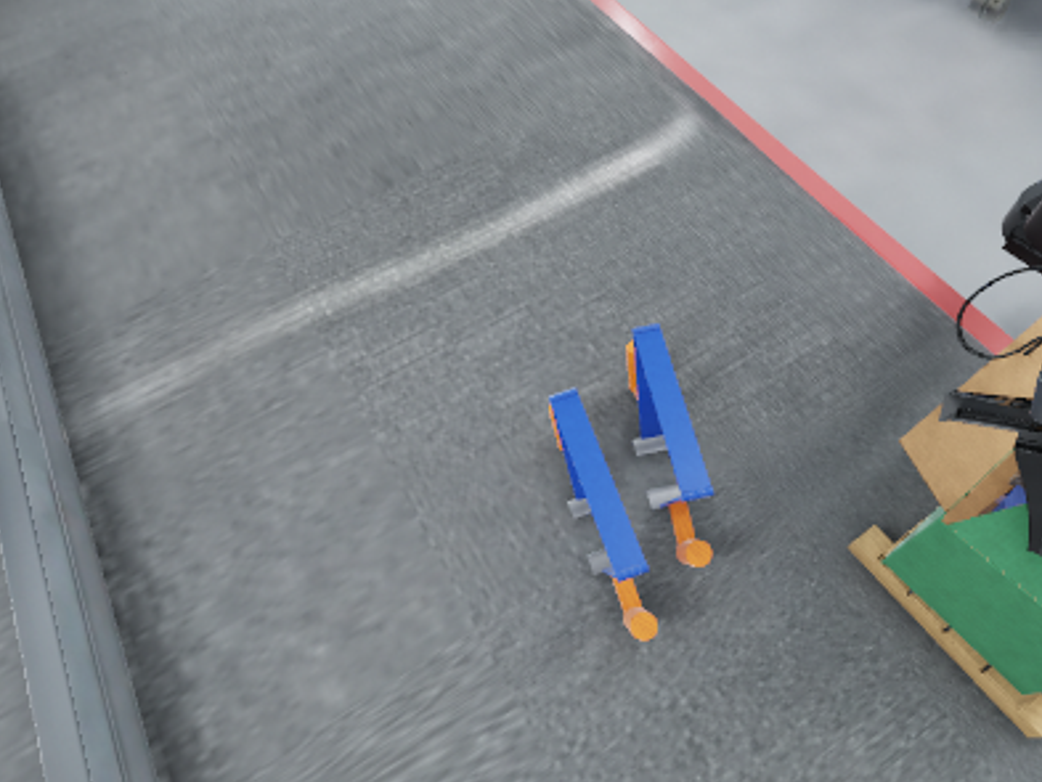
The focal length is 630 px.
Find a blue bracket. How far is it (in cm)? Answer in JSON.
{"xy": [645, 351], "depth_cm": 53.8}
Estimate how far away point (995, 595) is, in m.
0.451
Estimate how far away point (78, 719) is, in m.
0.477
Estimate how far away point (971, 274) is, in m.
1.709
